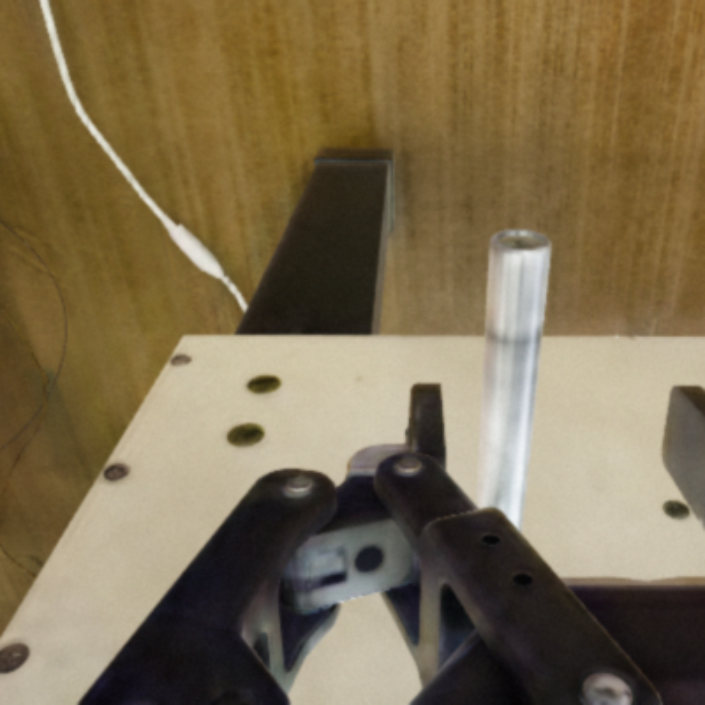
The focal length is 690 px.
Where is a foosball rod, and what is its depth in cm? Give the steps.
Pixel: (524, 293)
Edge pixels: (483, 376), (537, 382)
Size in the image = √((537 - 483)² + (382 - 376)²) = 54 px
Actual size ≈ 1.5 cm
Depth = focal length · actual size / size in the image = 690 · 1.5 / 54 = 19.2 cm
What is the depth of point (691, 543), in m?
0.326
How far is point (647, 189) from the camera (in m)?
1.017
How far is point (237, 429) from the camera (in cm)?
39.0
